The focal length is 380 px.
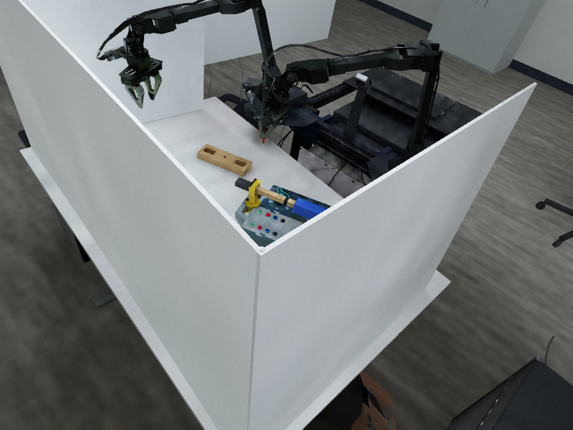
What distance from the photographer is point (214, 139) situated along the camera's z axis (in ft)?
4.823

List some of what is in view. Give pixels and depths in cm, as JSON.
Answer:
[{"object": "bar", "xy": [287, 202], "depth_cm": 105.2}, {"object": "block", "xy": [210, 151], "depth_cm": 138.7}, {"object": "yellow support", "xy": [251, 202], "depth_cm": 110.9}]

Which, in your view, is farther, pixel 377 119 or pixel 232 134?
pixel 377 119

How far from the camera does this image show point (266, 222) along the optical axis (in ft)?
3.523

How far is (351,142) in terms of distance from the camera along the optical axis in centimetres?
139.2

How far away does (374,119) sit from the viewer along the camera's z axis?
165.6cm

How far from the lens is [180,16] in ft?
3.447

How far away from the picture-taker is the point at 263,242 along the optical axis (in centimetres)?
103.9

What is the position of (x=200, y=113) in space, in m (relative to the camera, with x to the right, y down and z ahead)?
(-0.356, -0.417, 1.581)

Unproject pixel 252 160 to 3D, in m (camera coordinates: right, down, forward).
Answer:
(-0.125, -0.199, 1.408)

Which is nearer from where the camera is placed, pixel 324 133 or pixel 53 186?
pixel 53 186

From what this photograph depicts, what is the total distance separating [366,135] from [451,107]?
0.427 m

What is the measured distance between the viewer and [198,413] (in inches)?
31.01

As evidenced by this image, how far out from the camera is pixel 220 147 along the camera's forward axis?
1438mm

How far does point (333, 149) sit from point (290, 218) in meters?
0.501

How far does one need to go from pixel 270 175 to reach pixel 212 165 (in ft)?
0.687

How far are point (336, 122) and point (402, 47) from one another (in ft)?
2.465

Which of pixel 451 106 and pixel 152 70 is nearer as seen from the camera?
pixel 152 70
